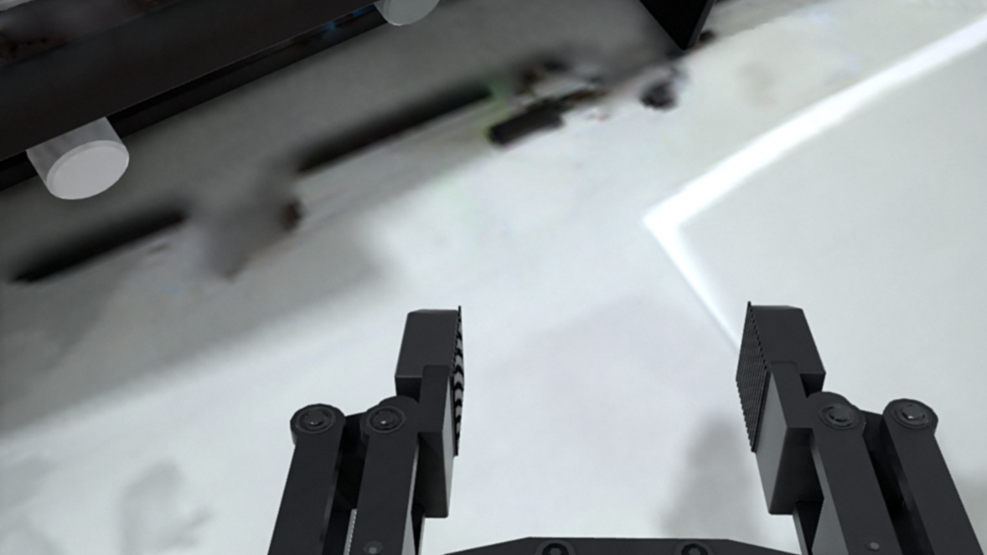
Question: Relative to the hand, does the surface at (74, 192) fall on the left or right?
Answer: left

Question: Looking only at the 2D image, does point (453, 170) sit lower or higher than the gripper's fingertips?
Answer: higher

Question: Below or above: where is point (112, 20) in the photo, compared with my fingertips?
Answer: above

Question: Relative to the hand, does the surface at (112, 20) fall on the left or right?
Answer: left

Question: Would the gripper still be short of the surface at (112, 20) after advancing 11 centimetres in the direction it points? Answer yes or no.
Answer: no

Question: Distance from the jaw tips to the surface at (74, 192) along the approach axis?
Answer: around 5.1 inches

